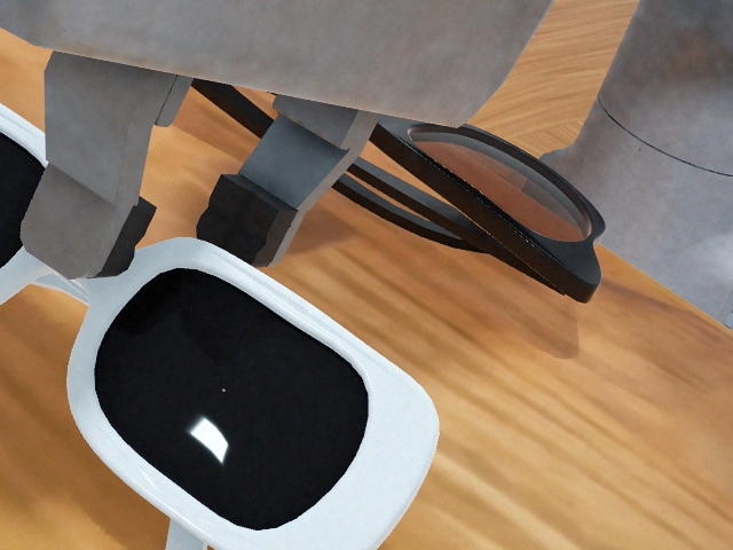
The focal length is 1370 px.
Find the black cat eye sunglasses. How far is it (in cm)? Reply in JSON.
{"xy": [518, 213], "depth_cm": 37.9}
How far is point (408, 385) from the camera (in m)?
0.259
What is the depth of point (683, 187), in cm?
75.1
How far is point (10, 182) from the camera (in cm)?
28.7
